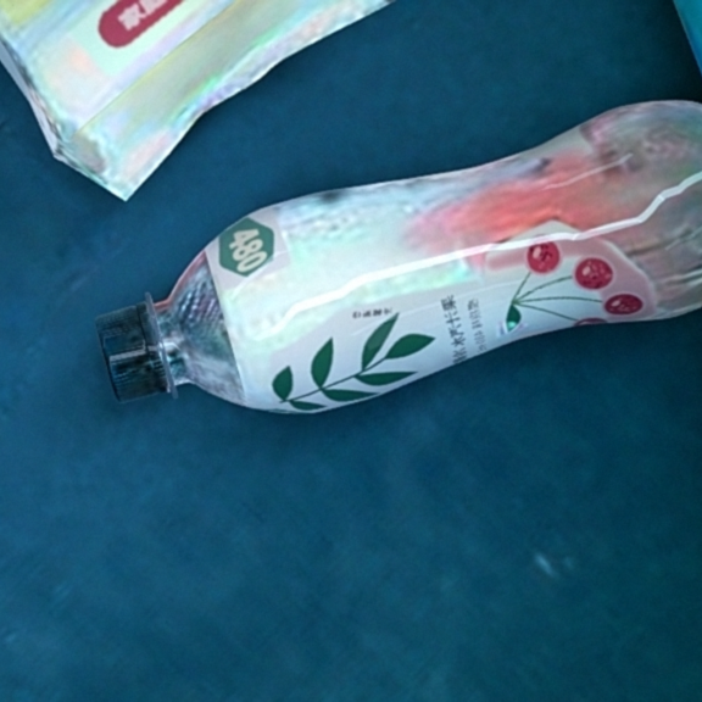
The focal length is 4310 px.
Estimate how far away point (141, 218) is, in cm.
142.9
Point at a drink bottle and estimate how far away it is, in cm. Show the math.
Position in the image: (358, 258)
Edge pixels: (421, 176), (470, 358)
Size in the image = √((470 − 421)² + (358 − 176)²) = 188 px
Real size ≈ 6.0 cm
Depth = focal length × real size ÷ size in the image = 4310 × 6.0 ÷ 188 = 137.6 cm
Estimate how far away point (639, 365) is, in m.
1.400
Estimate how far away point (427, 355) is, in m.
1.362
